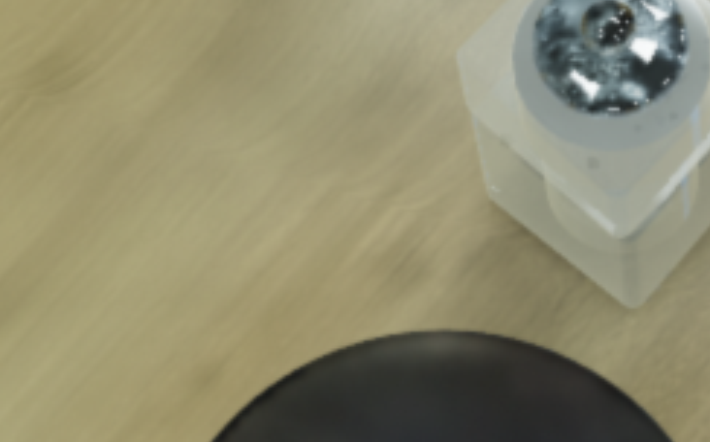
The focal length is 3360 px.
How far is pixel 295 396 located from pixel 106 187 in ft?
0.860

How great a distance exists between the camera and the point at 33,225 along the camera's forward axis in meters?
0.645

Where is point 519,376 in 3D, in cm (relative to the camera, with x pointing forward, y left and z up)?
(38.6, -1.9, -1.8)

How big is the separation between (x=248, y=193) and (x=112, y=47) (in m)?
0.041

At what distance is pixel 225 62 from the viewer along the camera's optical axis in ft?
2.133

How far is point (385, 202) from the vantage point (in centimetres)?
63.9

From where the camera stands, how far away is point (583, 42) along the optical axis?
0.556 metres

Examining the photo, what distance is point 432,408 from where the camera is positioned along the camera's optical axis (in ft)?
1.266

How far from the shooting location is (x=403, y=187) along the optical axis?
0.639m

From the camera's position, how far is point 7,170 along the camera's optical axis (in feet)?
2.127

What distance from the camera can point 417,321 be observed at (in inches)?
24.88

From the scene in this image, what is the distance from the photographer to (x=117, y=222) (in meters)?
0.643

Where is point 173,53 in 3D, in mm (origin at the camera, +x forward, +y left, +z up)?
(652, 35, 32)

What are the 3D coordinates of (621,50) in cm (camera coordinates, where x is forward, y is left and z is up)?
(55.0, -4.3, 2.8)

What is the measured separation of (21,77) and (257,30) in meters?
0.047
